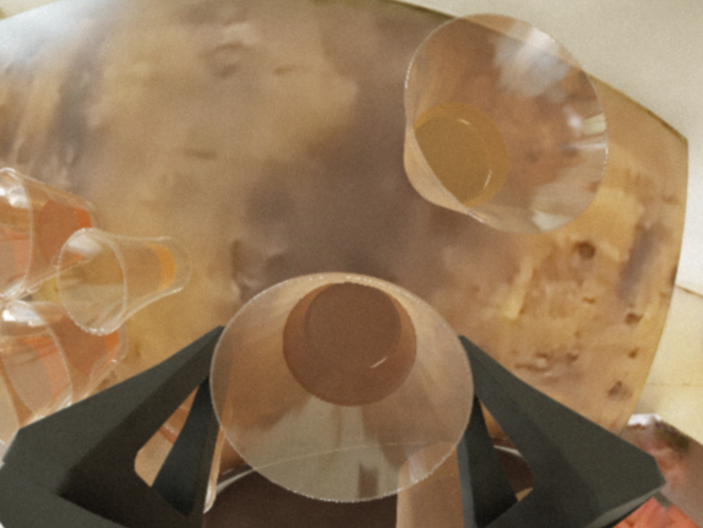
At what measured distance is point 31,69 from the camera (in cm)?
16.0

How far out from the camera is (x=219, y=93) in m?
0.169

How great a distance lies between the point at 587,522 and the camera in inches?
1.32

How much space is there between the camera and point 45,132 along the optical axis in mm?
167

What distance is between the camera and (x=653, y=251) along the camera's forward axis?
7.13 inches

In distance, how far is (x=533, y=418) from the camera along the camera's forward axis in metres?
0.058

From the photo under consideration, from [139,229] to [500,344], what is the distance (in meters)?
0.229

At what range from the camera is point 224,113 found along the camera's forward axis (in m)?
0.170

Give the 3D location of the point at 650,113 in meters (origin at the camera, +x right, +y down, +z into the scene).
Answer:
(0.234, -0.115, 0.170)

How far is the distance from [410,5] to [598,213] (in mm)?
179

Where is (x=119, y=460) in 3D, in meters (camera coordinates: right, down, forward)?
(-0.044, 0.038, 0.046)

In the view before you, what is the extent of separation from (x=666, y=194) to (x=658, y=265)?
0.185 ft

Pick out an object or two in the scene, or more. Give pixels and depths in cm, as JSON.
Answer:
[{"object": "plain glass", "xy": [330, 360], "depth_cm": 14.2}, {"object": "shot glass", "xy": [91, 270], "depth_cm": 12.6}]

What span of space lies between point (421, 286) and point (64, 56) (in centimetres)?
31.8

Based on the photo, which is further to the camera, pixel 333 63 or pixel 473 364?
pixel 333 63

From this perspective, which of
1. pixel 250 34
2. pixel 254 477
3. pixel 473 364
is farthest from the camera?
pixel 254 477

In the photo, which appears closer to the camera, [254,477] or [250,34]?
[250,34]

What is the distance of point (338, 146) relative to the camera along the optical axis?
6.81 inches
